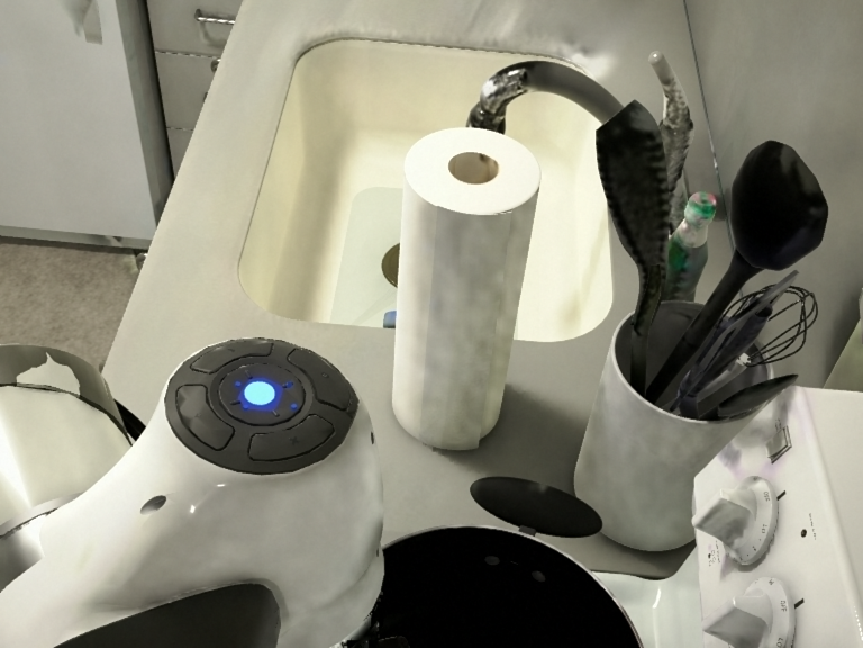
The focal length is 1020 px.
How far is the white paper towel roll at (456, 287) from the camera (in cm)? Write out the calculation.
True size ≈ 9.9 cm
Opposite edges: (397, 277), (520, 298)
Size in pixels = sqrt((520 - 397)^2 + (298 - 277)^2) = 125 px
Distance from the camera = focal length * true size / size in pixels = 1020 * 9.9 / 125 = 80.8 cm
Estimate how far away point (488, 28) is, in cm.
140.9
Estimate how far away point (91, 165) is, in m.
2.15
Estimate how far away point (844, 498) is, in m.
0.59
